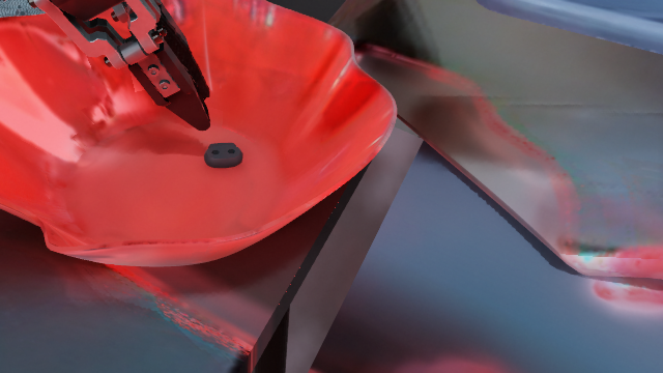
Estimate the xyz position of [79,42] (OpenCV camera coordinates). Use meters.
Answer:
(-0.113, -0.064, 0.346)

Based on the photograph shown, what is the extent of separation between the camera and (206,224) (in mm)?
408

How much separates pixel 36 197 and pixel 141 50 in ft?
0.33

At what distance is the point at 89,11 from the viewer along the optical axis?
341 millimetres

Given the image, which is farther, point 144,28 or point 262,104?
point 262,104

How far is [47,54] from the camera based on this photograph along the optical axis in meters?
0.45

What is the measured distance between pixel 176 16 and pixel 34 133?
0.12 meters

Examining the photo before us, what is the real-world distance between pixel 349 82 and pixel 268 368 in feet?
1.96

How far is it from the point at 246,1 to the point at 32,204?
0.574 ft

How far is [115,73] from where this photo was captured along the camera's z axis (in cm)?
46.7

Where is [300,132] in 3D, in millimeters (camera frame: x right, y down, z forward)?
(-18, -31, 444)

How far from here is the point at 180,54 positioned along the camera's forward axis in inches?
16.32

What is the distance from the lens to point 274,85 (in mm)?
462

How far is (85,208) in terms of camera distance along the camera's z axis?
0.41 m

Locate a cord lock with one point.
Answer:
(226,160)

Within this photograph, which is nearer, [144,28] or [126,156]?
[144,28]

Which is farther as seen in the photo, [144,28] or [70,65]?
[70,65]

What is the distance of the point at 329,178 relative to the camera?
39.5cm
